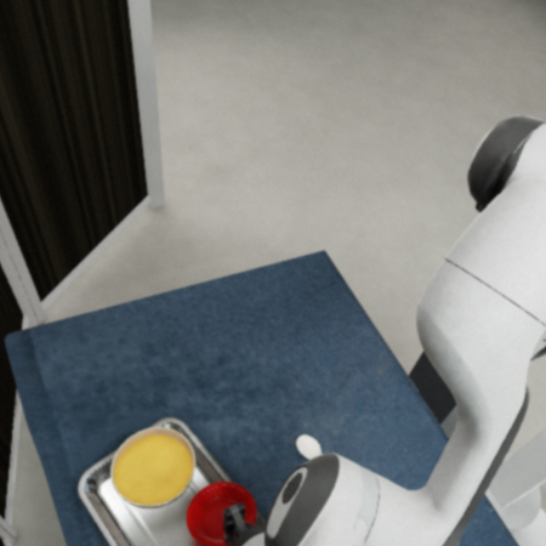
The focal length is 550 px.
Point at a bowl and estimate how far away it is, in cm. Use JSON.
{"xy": [141, 464], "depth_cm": 79.3}
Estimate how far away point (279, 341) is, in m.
1.018
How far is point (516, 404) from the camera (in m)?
0.494
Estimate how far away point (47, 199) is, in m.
1.530
